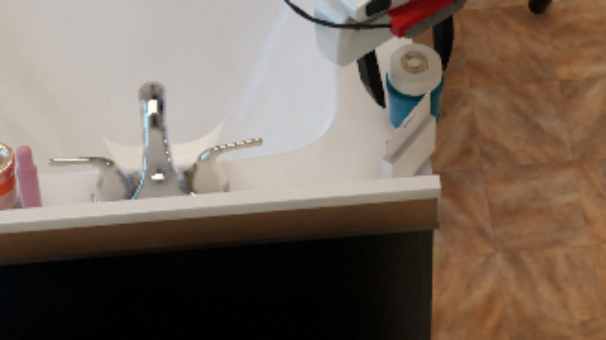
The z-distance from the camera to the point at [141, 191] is 3.05 meters.
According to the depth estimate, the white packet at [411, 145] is 3.03 meters from the camera.
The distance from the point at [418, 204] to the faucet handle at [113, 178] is 0.33 meters.
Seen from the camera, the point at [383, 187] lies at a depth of 3.00 meters.
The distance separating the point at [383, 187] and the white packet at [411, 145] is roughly 0.07 meters.
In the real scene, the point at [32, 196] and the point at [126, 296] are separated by 0.17 meters, point to point.
